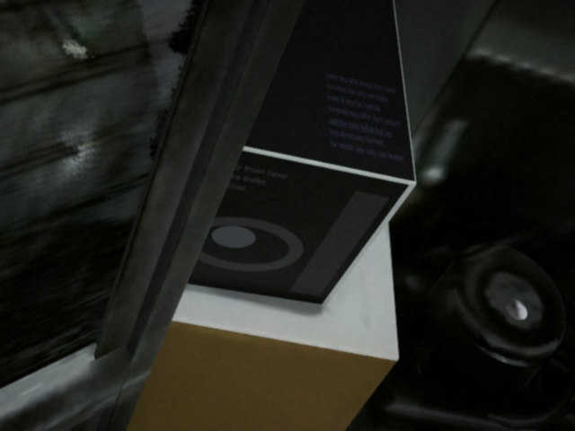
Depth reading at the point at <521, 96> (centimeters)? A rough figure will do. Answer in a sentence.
The depth is 43cm.

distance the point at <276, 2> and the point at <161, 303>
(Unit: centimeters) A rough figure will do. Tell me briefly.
Best guess: 13cm.

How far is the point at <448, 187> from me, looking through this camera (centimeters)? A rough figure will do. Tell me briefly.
About 47cm.

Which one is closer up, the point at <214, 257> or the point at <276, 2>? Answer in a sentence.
I'd say the point at <276, 2>.

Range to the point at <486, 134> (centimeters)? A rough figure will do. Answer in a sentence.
The camera is 45cm from the point at <486, 134>.

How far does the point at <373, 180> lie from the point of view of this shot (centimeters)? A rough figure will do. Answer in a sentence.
Its depth is about 35cm.

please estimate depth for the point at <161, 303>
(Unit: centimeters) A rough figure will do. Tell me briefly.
Looks like 31cm.

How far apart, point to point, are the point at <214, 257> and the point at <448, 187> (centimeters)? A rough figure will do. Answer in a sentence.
I'd say 15cm.

